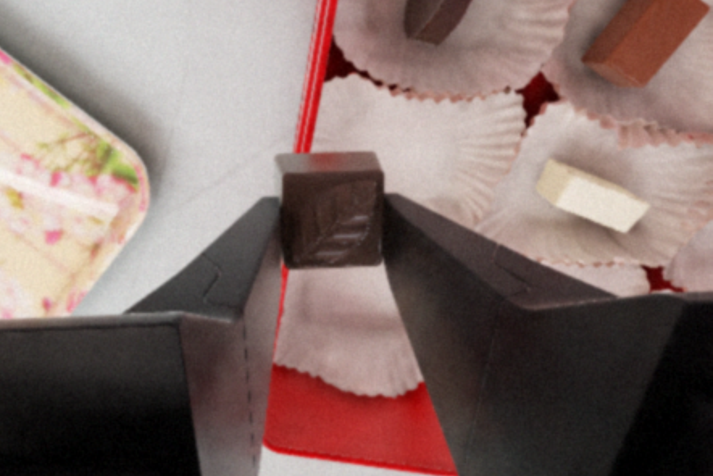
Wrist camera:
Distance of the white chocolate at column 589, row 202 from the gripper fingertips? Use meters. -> 0.129 m
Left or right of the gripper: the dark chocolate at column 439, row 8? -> right
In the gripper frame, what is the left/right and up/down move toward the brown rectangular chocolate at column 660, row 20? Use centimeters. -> right: 12.6 cm, up: 3.7 cm
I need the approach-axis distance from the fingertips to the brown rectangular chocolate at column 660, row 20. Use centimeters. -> 6.8 cm
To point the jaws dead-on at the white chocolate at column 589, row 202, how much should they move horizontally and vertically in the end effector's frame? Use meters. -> right: 0.112 m, down: 0.029 m
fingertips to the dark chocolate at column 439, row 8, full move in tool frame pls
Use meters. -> right: 0.046 m, up: 0.042 m, forward: 0.066 m
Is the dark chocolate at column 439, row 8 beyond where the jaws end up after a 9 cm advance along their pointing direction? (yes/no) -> no
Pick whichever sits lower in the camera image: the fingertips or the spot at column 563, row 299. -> the spot at column 563, row 299
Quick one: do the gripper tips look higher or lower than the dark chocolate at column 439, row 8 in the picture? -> lower
